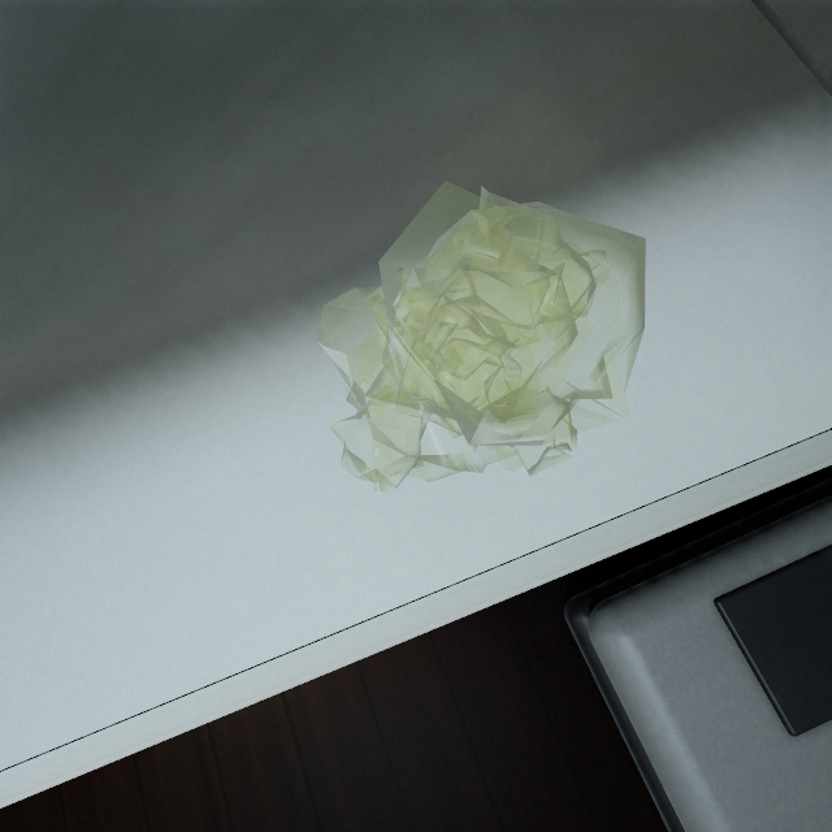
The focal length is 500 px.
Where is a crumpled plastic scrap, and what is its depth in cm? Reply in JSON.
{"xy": [528, 295], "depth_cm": 13.7}
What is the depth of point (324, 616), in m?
0.185
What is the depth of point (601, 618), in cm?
60.3
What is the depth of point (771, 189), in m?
0.215
